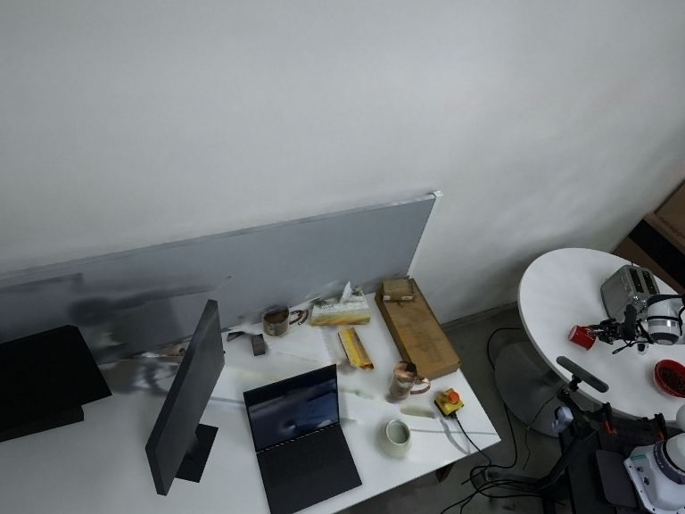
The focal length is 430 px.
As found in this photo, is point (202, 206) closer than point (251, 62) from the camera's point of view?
No

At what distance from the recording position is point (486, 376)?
2589mm

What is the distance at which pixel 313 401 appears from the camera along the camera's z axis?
145.7 centimetres

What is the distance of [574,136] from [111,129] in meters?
1.627

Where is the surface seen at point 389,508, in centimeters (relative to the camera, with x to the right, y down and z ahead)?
(22.7, 121.8, 208.0)

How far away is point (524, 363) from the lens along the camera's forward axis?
2.614m

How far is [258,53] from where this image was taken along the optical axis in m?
0.996

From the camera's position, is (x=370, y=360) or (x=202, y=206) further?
(x=370, y=360)

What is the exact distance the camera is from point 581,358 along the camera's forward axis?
1866mm

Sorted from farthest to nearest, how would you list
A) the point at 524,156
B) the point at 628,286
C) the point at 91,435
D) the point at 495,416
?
the point at 495,416
the point at 628,286
the point at 524,156
the point at 91,435

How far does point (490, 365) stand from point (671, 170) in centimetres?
143.6

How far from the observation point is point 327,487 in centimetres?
142.5

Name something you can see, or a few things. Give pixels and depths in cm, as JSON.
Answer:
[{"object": "tissue box", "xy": [355, 302], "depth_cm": 183.7}, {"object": "laptop", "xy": [301, 471], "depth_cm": 144.6}, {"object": "red mug", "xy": [579, 332], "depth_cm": 185.7}, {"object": "yellow brown package", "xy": [348, 342], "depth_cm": 177.1}, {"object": "long cardboard box", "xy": [425, 335], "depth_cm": 176.6}, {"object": "glass mug", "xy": [276, 327], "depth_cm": 170.6}]

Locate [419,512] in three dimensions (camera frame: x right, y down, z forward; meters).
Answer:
(0.375, 1.241, 2.082)

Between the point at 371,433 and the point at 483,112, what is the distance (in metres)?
1.185

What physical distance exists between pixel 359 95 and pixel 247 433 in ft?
3.890

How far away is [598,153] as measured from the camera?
1.862 meters

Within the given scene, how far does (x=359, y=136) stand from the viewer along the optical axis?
1.293 m
